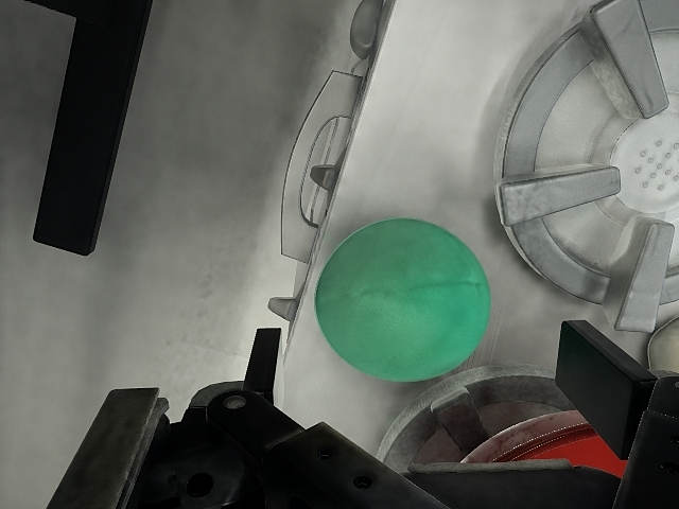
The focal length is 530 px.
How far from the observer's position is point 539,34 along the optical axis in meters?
0.218

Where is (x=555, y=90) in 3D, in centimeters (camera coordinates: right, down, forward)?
(8.6, -6.6, 21.4)

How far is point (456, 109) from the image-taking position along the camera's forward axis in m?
0.225

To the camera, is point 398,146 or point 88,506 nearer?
point 88,506

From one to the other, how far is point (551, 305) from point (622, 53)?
11.2 cm

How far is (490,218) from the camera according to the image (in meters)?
0.239

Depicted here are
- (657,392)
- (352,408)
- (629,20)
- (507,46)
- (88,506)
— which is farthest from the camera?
(352,408)

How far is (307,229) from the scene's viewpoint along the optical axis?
0.350m

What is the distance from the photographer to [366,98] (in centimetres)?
22.2

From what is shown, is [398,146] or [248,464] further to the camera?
[398,146]

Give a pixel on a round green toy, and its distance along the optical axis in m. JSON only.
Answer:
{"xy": [402, 297], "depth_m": 0.183}

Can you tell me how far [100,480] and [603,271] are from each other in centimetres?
22.5

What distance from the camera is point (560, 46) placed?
0.210 meters

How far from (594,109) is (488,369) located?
124mm

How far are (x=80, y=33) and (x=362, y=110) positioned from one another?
0.471 metres

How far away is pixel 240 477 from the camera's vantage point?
10.9 cm

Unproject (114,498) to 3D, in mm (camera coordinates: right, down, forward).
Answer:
(-33, 36, 79)

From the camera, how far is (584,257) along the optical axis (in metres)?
0.239
